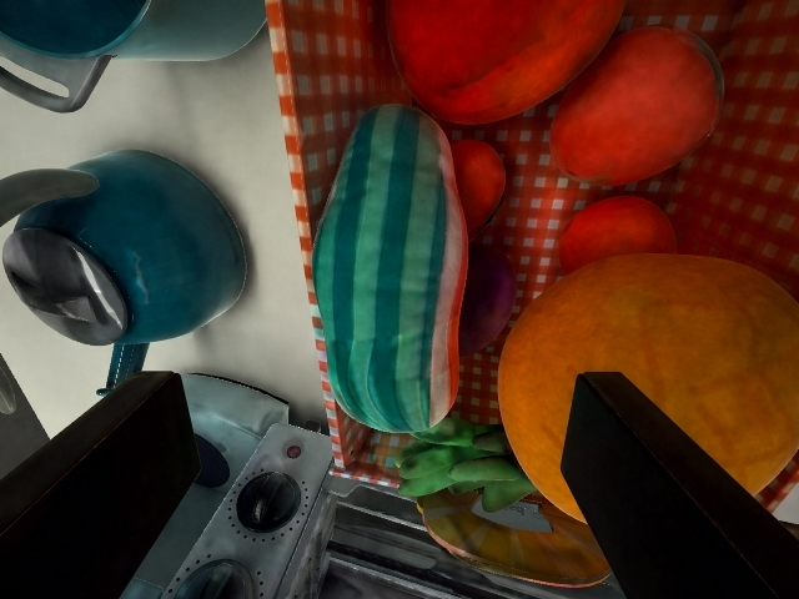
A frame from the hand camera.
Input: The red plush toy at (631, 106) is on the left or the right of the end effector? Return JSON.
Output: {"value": "right"}
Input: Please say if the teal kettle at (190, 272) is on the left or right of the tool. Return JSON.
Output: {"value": "left"}
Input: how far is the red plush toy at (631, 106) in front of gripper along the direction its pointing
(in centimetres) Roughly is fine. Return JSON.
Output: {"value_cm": 8}
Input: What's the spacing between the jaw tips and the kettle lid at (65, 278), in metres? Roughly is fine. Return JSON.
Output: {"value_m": 0.20}
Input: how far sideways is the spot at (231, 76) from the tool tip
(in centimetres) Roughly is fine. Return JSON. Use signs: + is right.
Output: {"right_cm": -9}
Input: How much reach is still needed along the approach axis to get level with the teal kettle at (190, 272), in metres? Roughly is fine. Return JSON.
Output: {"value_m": 0.15}
